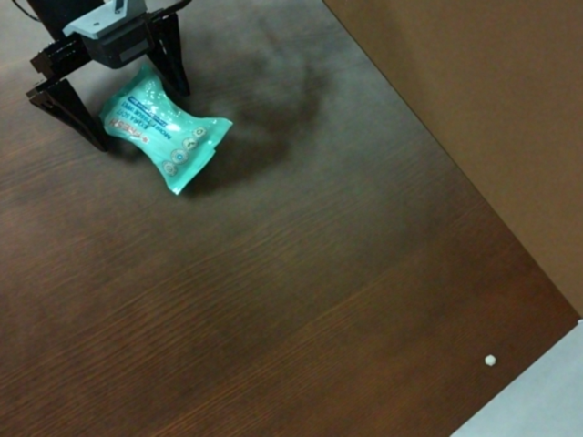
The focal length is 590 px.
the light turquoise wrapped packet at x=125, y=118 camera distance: 541 millimetres.
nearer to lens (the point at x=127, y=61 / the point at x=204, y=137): The point at x=127, y=61.
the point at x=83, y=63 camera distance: 552 millimetres.
